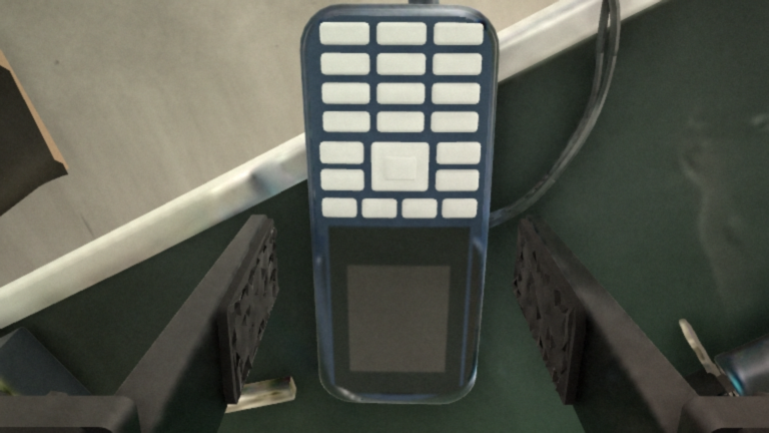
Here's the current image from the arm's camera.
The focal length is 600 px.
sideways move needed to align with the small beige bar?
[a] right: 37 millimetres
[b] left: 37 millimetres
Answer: b
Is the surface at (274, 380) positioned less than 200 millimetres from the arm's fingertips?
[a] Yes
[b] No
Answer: a
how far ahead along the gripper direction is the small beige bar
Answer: 18 millimetres
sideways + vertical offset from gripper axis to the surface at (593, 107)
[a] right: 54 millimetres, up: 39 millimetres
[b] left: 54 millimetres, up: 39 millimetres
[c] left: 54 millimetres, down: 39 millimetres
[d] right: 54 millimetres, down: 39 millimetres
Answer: a
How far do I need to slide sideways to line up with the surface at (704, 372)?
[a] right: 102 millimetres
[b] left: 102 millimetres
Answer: a
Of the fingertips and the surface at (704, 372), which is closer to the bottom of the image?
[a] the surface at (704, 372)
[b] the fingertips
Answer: a
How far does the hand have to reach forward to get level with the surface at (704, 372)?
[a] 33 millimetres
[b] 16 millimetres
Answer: b
